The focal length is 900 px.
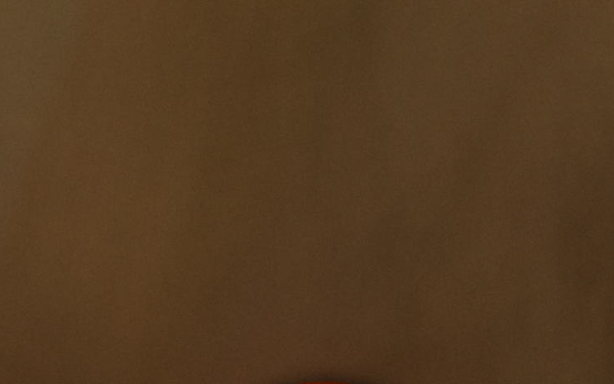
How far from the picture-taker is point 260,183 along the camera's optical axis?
104 mm

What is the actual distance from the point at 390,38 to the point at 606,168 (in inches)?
1.37

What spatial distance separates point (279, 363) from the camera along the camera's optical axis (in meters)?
0.12

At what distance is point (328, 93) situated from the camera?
0.333 ft

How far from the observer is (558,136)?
111mm

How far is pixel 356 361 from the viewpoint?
0.12 meters

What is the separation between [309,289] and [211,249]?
1.4 cm

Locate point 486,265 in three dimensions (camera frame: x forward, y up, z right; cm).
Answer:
(11.6, -0.9, 2.3)

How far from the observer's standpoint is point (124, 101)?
96 millimetres

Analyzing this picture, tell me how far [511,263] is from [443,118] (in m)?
0.02

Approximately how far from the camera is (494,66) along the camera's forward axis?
0.344ft

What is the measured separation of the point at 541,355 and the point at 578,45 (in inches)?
1.72

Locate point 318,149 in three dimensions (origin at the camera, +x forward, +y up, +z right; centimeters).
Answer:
(10.4, 0.5, 0.1)

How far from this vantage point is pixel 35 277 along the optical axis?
10.2 centimetres

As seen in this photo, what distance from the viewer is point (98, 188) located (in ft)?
0.33

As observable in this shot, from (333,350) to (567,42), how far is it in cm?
4.8

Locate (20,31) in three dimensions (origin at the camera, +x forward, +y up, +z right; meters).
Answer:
(0.091, 0.016, -0.029)
